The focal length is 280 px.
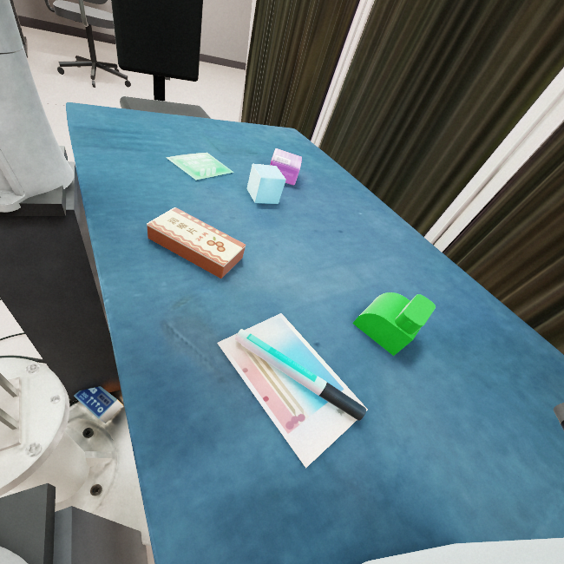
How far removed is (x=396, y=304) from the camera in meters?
0.368

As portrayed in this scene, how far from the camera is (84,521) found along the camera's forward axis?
0.167m

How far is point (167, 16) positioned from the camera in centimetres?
138.7

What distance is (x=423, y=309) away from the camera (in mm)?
347

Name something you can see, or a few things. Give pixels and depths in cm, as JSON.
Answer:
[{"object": "green flat packet", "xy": [201, 163], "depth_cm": 56.4}, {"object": "light blue cube", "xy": [269, 180], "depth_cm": 50.4}, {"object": "teal marker", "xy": [259, 350], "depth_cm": 27.3}, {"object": "green block", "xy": [403, 324], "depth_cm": 33.2}]

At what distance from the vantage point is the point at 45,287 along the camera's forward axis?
1.360ft

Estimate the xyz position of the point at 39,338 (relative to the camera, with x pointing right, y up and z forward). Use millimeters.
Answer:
(-495, -130, 474)

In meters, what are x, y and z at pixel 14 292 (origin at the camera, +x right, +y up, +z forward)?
(-0.448, -0.032, 0.395)

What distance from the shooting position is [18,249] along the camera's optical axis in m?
0.360

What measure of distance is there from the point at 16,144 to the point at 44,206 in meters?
0.068

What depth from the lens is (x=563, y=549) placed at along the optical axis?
12.5cm

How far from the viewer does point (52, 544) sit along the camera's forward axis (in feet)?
0.432
